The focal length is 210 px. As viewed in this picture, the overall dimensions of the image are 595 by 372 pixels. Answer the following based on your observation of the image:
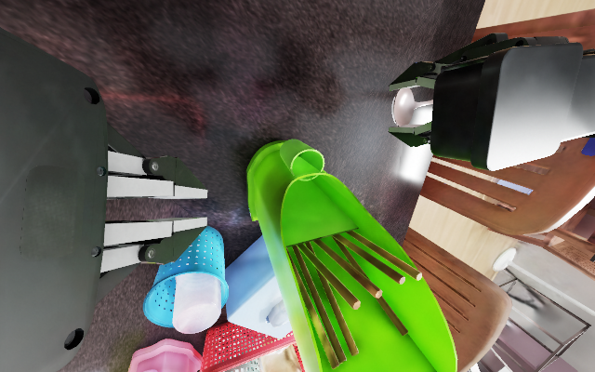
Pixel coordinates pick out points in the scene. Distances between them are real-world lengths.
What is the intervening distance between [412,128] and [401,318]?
0.197 metres

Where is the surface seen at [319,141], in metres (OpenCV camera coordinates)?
(0.035, -0.072, 0.345)

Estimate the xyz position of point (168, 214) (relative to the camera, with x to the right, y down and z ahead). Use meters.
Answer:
(-0.186, 0.041, 0.307)

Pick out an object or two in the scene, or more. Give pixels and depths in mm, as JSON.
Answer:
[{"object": "chopstick", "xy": [377, 292], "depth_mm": 145}, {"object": "red tray", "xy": [231, 364], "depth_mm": 360}]

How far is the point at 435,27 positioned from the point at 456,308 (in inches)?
26.11

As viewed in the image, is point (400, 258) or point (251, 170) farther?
point (251, 170)

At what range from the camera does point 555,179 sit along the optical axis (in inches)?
15.15

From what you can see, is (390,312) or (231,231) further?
(231,231)

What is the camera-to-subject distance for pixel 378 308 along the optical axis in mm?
213

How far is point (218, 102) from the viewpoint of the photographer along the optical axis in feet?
0.888

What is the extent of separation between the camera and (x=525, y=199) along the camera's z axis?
1.375ft

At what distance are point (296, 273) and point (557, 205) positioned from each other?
0.502 metres

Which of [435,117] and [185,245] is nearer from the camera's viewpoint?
[435,117]

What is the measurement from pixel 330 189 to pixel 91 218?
0.251 metres

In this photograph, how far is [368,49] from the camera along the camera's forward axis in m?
0.311

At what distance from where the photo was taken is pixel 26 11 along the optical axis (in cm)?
18.8

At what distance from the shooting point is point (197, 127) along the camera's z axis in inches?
10.78

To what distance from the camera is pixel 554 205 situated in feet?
1.275
